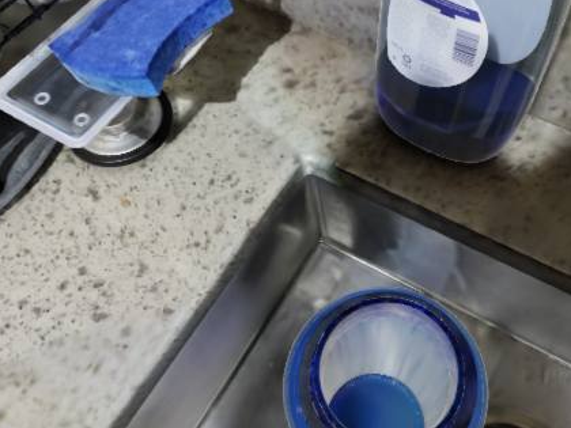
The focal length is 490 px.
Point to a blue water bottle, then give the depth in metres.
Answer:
(397, 393), 0.434 metres

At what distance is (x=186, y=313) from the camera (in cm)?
34.0

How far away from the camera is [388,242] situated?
435mm

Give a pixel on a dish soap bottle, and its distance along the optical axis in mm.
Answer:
(491,22), 252 mm

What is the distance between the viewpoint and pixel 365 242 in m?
0.465

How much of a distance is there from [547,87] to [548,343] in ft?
0.739

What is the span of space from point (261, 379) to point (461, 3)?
1.174 ft

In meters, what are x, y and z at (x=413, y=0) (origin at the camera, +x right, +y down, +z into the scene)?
(0.073, -0.119, 0.273)

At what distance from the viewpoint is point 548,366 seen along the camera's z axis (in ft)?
1.399

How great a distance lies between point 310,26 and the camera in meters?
0.450

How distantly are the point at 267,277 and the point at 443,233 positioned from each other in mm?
162

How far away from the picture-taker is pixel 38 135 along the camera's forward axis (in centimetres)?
42.2

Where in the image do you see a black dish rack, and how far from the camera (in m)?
(30, 74), 0.355 m

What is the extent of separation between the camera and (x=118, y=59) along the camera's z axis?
1.059ft

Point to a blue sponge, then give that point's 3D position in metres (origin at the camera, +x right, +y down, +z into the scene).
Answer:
(191,2), at (-0.058, -0.138, 0.342)

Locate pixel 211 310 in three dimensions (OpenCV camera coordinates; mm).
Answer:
(-51, 70, 367)

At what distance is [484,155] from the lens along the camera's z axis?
346 millimetres

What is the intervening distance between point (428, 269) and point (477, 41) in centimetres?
22.3
